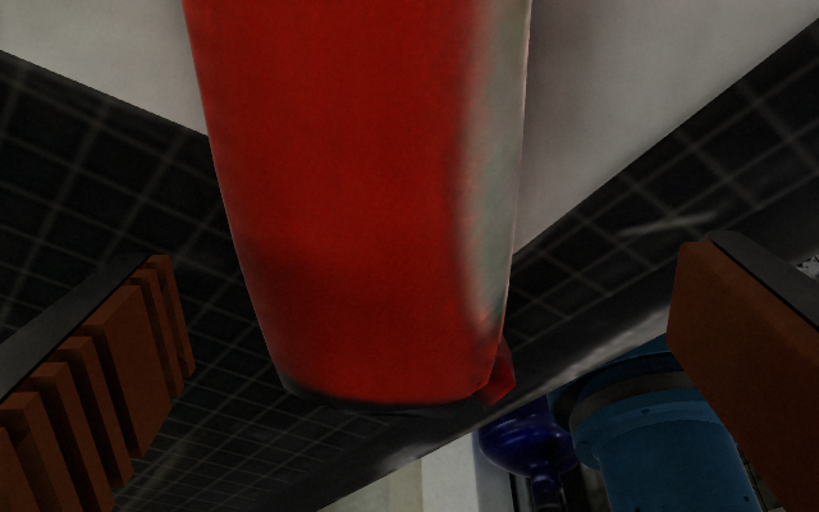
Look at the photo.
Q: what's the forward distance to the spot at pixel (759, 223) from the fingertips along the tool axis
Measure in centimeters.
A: Still 3.0 cm.
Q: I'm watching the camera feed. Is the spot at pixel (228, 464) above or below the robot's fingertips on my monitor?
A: The spot at pixel (228, 464) appears below the robot's fingertips in the image.
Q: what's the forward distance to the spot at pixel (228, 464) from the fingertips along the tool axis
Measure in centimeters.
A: Still 6.6 cm.
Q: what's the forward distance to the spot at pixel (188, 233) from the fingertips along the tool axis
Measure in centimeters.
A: Still 2.7 cm.
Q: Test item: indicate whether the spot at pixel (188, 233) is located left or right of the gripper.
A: Left.
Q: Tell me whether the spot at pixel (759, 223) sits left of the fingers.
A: Nope.
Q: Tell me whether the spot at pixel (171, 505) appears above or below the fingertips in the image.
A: The spot at pixel (171, 505) appears below the fingertips in the image.
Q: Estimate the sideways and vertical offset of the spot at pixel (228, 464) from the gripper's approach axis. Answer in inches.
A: Go 2.2 in left and 3.5 in down.
